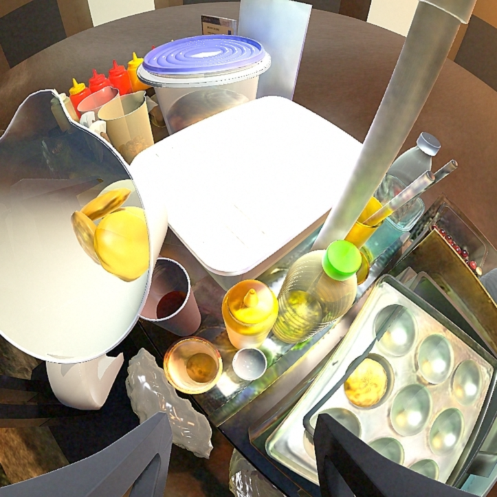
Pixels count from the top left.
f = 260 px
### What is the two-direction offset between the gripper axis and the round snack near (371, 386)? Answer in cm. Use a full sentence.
The sideways and vertical offset from the gripper's axis to the round snack near (371, 386) is 13.3 cm to the right and 11.0 cm down.

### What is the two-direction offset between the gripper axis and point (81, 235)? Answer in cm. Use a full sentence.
The gripper is lined up with point (81, 235) once it moves 13.0 cm to the left and 5.4 cm up.

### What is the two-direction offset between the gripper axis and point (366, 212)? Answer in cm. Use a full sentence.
The gripper is lined up with point (366, 212) once it moves 18.4 cm to the right and 6.7 cm up.

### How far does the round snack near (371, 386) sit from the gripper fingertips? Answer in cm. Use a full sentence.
The distance separating the round snack near (371, 386) from the fingertips is 22.1 cm.

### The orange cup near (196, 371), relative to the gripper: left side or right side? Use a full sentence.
Aligning the TCP with the orange cup near (196, 371) requires a shift to the left.

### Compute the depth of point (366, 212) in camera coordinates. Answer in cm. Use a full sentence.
From where the picture was taken, point (366, 212) is about 36.7 cm away.

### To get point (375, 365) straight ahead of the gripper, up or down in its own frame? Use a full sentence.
In the tool frame, pointing straight at point (375, 365) requires the gripper to move down.

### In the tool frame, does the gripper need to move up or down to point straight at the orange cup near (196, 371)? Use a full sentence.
For pointing at the orange cup near (196, 371), the required vertical shift in gripper coordinates is down.

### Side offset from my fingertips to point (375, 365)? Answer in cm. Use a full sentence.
Taken left-right from the claw, point (375, 365) is located 14.1 cm to the right.

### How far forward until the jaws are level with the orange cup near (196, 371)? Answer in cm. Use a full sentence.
Along the tool axis, the orange cup near (196, 371) sits beyond the tool tip by 25.0 cm.

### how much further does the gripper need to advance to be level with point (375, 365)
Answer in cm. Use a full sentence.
For the fingertips to be even with point (375, 365), the arm must advance 15.3 cm.

